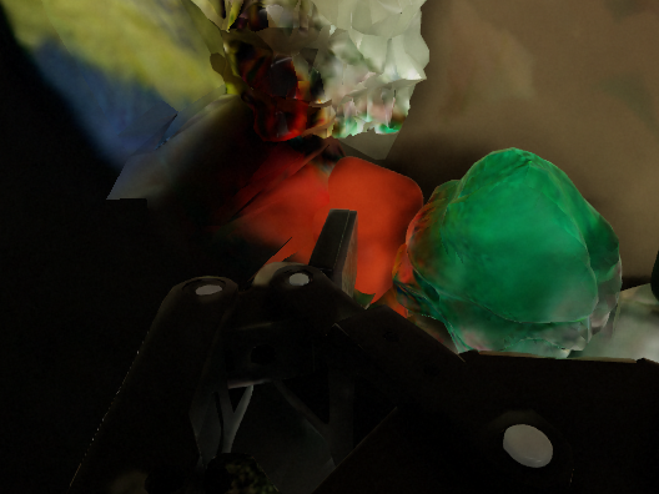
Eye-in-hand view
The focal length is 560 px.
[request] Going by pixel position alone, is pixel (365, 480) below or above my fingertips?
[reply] below
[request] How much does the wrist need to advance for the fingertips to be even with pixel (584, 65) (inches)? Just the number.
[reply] 0.3
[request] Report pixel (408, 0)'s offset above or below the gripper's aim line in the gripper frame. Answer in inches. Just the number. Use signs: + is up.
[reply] 2.5
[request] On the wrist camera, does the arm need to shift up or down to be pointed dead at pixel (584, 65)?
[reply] up
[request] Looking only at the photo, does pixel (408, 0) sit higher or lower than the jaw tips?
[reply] higher
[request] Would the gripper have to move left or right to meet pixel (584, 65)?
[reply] right
